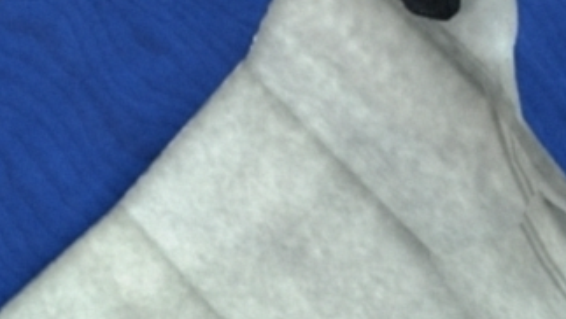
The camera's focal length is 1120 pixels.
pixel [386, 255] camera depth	12.4 inches
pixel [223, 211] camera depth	13.4 inches
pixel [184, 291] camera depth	14.2 inches
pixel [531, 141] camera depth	9.4 inches
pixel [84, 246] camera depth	14.2 inches
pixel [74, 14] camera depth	14.9 inches
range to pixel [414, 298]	12.5 inches
